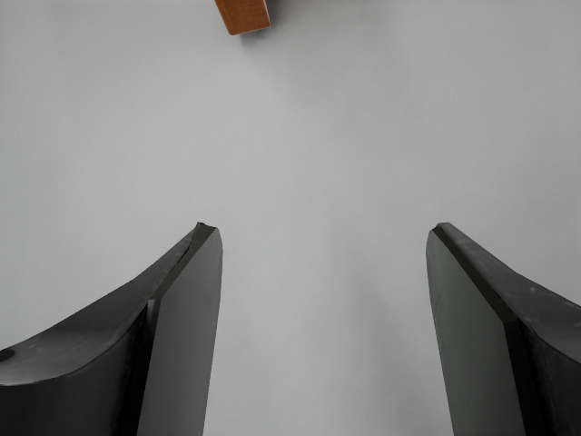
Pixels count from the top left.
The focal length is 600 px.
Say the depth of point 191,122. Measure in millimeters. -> The depth is 331 mm.
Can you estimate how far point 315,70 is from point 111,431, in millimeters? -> Straight line: 233 mm.
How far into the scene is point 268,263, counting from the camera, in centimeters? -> Point 268,263 sits about 30.0 cm away.
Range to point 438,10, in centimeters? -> About 25.8 cm from the camera.
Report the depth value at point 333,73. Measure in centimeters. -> The depth is 28.4 cm.
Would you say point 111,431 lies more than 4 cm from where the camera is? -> yes
